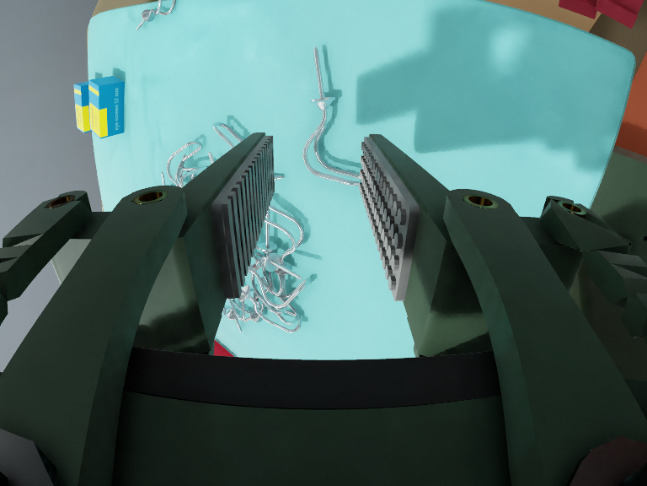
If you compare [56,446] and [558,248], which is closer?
[56,446]

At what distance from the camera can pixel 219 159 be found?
3.26 inches

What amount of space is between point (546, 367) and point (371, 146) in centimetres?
9.2

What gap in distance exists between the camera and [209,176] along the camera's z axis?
7.0 centimetres

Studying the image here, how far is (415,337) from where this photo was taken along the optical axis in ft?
0.195

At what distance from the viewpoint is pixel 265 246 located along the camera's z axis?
225 mm

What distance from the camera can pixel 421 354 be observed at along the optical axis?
0.188 ft

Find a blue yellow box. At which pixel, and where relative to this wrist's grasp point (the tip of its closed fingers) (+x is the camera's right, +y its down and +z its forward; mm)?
[108, 96], offset (-218, -121, 152)

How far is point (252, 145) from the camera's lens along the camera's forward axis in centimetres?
9.7

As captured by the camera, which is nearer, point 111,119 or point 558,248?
point 558,248

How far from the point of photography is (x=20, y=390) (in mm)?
15

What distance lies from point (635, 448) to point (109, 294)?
1.65 inches

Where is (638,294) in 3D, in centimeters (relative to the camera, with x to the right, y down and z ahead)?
(3.6, 0.6, 2.6)

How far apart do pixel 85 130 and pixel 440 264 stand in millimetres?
436

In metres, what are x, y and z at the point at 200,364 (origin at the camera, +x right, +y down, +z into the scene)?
(-0.010, 0.010, 0.026)

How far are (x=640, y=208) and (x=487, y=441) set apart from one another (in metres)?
0.865

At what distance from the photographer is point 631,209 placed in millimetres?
532

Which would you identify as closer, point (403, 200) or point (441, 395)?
point (441, 395)
